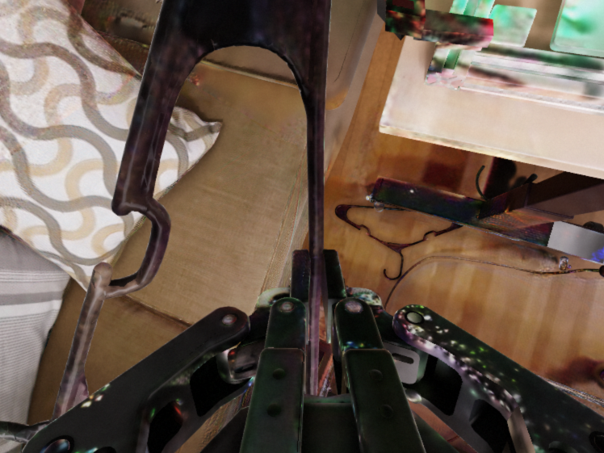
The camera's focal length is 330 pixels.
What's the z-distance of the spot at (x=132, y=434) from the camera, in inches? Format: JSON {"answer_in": 2.8}
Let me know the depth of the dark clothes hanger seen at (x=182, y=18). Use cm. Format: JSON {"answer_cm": 9.2}
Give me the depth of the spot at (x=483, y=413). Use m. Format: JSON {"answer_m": 0.093}
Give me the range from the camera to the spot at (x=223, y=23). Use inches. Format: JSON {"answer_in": 3.8}
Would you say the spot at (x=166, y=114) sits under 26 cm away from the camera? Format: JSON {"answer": true}
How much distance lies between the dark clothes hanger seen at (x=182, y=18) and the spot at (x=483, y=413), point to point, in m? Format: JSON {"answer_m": 0.141}
